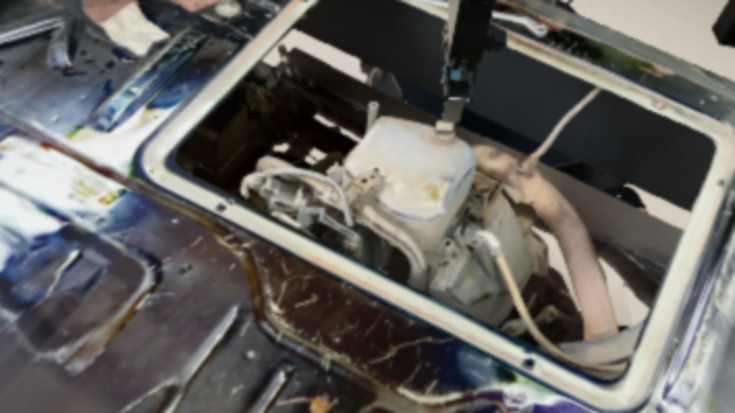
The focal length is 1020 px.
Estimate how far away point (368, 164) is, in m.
1.335
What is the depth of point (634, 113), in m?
1.565
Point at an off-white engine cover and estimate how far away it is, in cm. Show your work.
Pixel: (428, 198)
Edge pixels: (365, 135), (464, 211)
Size in the image = √((464 - 365)² + (211 - 135)²) = 125 px
Real size ≈ 17.2 cm
Depth = focal length · real size / size in the image = 1020 · 17.2 / 125 = 140.4 cm
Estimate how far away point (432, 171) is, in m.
1.340
